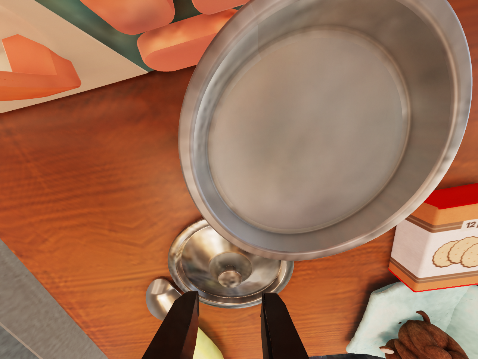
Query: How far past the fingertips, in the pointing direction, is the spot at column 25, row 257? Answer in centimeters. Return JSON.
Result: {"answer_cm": 3}
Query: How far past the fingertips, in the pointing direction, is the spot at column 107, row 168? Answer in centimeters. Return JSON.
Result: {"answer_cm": 3}
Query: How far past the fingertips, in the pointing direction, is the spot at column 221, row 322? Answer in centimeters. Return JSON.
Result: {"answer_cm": 3}
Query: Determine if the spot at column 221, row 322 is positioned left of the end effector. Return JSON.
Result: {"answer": true}
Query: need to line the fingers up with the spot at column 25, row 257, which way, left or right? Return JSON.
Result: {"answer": "left"}
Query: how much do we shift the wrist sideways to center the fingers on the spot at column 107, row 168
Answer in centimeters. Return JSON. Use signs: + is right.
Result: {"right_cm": -8}
